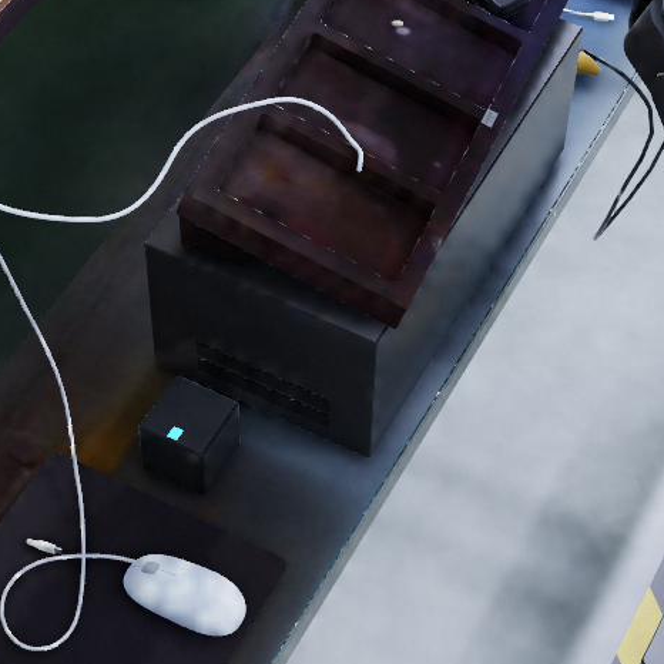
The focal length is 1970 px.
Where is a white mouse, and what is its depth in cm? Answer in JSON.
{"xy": [170, 594], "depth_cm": 176.7}
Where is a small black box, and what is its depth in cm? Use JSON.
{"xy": [170, 439], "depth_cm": 182.5}
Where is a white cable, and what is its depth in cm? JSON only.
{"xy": [282, 99], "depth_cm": 175.8}
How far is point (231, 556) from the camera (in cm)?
183.0
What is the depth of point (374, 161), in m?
1.82
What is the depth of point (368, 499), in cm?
188.1
